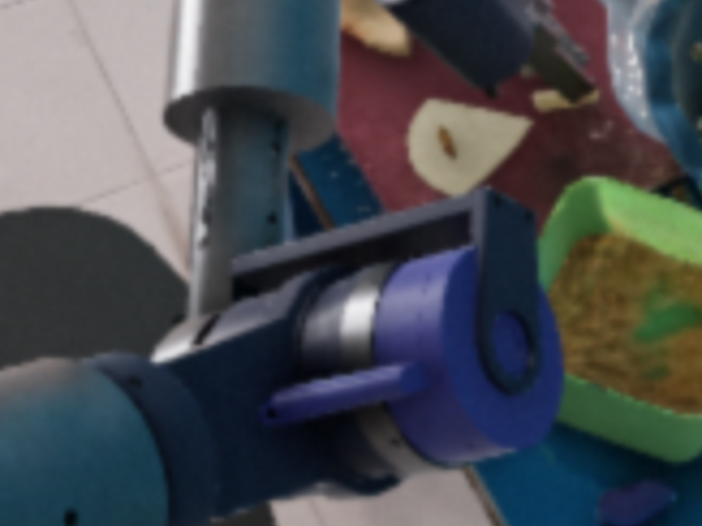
The z-distance from the camera to the green rectangular container at column 635, row 217 is 99.3 centimetres.
The z-distance from the camera to point column 661, row 230 is 99.1 centimetres.
The z-distance from the camera to point column 101, row 433 is 53.7 centimetres.
The z-distance from the camera to point column 557, row 303 is 99.6 centimetres.
The z-distance from the camera to point column 566, row 519 is 94.2 centimetres.
The z-distance from the camera to point column 462, row 411 is 61.2 centimetres.
The image puts point column 497, row 122 at a depth of 107.5 centimetres.
